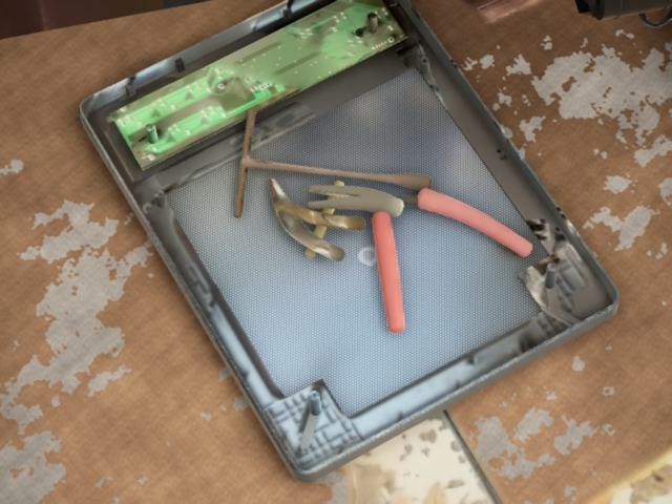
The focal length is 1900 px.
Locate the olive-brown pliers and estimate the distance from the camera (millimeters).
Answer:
(286, 209), 1420 millimeters

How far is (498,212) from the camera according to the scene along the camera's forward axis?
143.1 centimetres

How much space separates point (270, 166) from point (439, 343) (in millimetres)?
191

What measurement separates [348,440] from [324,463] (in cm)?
3.0

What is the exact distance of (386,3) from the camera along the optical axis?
1517mm

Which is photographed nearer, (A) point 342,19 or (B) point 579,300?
(B) point 579,300

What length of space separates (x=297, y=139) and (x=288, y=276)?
119 millimetres

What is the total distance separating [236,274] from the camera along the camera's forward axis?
4.638 ft

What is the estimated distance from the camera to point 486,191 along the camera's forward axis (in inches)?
56.66

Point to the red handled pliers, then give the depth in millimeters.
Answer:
[360,195], 1424 millimeters

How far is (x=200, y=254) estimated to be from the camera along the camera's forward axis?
4.666 ft

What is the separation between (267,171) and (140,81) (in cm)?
12.7

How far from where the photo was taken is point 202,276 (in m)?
1.410

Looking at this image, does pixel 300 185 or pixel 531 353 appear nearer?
pixel 531 353

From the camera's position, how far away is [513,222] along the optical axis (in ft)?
4.681

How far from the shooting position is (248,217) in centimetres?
143.5

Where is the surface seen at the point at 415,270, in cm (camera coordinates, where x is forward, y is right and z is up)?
(141.1, 5.9, -1.4)

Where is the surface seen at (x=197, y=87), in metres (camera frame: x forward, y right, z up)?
(1.473, -0.107, 0.128)
